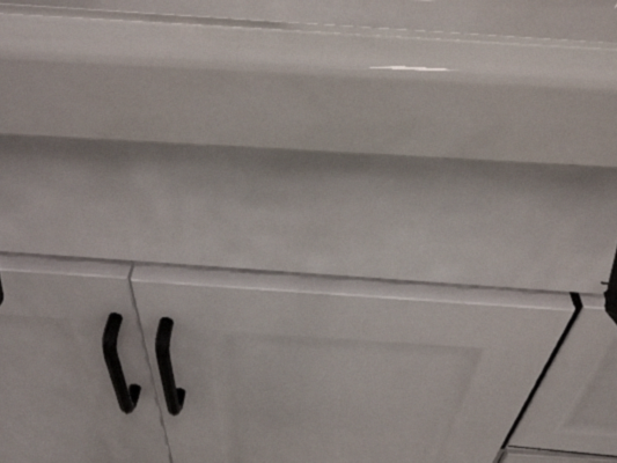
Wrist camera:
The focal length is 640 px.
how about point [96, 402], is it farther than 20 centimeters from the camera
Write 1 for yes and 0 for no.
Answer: 1
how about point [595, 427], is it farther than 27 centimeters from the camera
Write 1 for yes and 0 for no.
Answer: 1
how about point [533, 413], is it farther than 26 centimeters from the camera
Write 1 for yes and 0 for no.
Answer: 1
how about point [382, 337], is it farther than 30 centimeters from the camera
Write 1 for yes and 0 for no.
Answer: 1
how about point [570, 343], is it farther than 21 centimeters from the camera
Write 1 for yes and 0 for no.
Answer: 1
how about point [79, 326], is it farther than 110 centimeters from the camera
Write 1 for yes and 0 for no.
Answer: 0
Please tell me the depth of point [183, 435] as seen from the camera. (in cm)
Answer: 55.1
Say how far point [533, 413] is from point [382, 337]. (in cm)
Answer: 16.2
